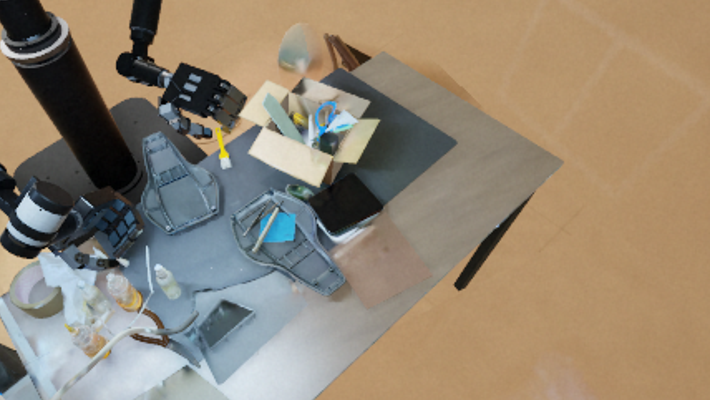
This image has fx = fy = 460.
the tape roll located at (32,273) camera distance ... 86.9 cm.
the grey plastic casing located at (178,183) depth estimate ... 106.5 cm.
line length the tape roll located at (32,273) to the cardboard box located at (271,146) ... 59.0 cm.
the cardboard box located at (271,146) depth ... 102.6 cm.
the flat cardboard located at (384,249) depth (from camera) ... 101.6 cm.
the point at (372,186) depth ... 110.8 cm.
